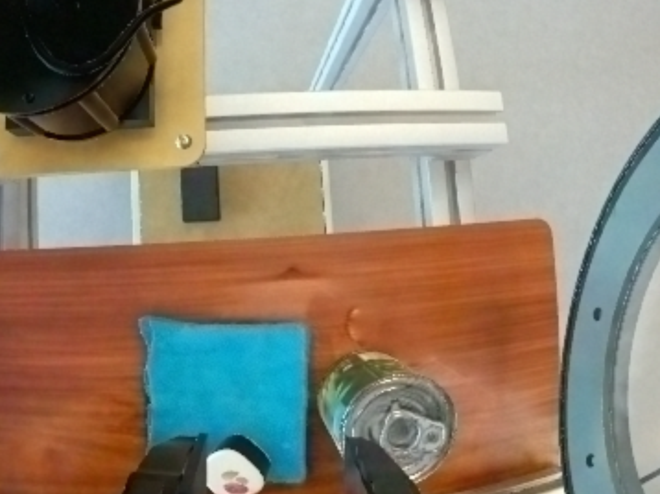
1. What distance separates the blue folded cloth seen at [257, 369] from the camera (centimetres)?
32.5
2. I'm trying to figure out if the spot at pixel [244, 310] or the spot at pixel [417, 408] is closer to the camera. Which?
spot at pixel [417, 408]
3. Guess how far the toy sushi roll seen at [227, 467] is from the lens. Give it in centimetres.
28.8
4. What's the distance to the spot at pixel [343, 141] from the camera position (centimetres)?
30.7
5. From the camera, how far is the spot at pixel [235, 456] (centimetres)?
28.9
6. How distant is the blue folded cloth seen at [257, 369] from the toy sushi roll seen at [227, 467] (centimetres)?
6.7
